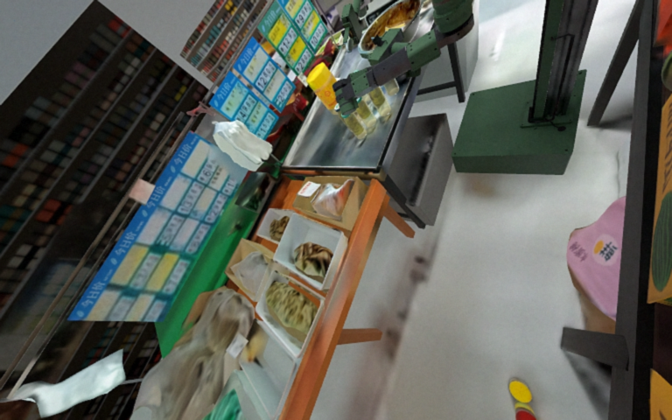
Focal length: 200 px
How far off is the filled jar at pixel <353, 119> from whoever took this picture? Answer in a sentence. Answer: The filled jar at pixel <353, 119> is at a depth of 99.8 centimeters.
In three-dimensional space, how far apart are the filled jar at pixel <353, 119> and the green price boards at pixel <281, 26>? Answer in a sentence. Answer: A straight line from the filled jar at pixel <353, 119> to the green price boards at pixel <281, 26> would be 85.7 centimeters long.
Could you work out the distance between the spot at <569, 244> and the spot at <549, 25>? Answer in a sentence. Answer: As the crow flies, the spot at <569, 244> to the spot at <549, 25> is 83.1 centimeters.
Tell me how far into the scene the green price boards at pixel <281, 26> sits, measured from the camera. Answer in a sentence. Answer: The green price boards at pixel <281, 26> sits 126.6 centimeters from the camera.
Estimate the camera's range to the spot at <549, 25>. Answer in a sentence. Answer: The range from the camera to the spot at <549, 25> is 72.4 centimeters.
